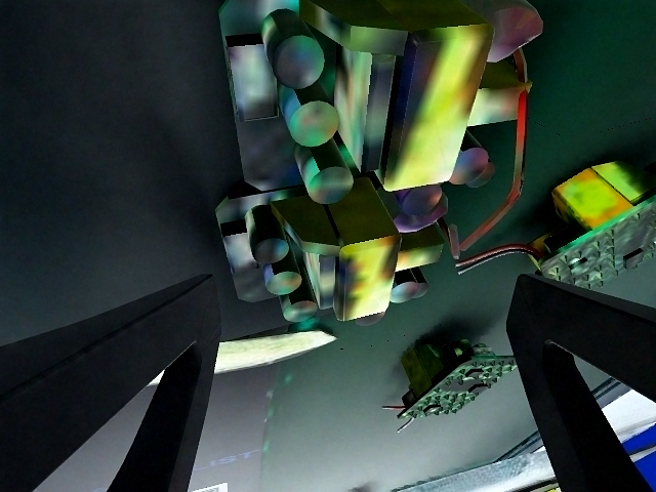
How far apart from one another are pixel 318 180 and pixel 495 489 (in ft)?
1.598

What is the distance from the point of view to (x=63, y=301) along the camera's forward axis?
93mm

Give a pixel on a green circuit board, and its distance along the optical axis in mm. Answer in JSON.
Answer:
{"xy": [460, 371], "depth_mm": 156}

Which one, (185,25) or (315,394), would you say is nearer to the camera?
(185,25)

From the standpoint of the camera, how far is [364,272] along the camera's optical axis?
80mm

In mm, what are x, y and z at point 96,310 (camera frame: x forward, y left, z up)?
(98, 54, -15)

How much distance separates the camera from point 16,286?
87 millimetres

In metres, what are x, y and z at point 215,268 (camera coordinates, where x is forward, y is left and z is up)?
(0.099, 0.027, -0.005)

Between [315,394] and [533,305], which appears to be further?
[315,394]

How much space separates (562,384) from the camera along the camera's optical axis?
0.239ft

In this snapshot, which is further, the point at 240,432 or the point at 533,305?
the point at 240,432

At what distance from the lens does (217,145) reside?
0.076 meters

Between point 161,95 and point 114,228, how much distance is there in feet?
0.099

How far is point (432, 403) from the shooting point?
0.175 metres

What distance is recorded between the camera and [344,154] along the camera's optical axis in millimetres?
82

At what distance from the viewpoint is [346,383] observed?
7.40 inches

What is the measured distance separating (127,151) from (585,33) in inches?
3.74

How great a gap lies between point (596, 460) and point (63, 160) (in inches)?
3.86
